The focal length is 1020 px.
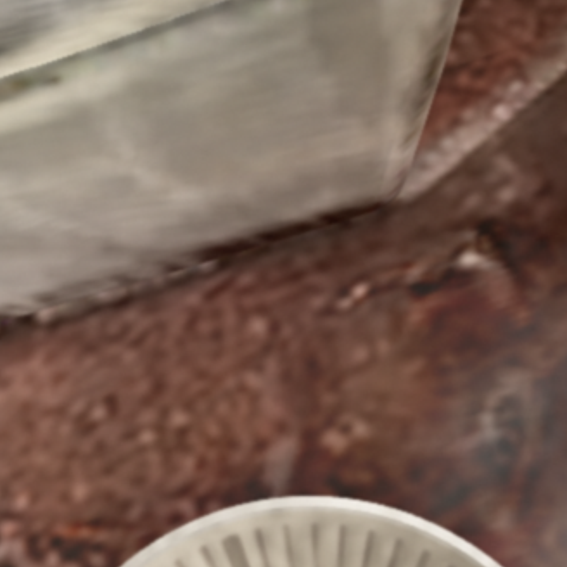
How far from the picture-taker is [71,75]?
0.112 meters

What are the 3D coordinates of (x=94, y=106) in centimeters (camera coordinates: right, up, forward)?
(-2.2, 2.1, 11.9)

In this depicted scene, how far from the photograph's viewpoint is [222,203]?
151mm

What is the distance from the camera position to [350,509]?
4.31 inches

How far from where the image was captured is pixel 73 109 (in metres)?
0.118

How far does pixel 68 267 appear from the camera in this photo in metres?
0.155

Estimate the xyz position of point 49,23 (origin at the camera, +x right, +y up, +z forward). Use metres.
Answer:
(-0.023, 0.025, 0.099)

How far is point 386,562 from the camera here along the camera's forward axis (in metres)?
0.117

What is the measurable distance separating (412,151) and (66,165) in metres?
0.057

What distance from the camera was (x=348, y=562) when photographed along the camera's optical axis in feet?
0.391

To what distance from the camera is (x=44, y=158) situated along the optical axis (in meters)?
0.125

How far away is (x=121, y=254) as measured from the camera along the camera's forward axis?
156mm

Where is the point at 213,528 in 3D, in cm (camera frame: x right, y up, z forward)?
(-0.8, -2.7, 11.0)
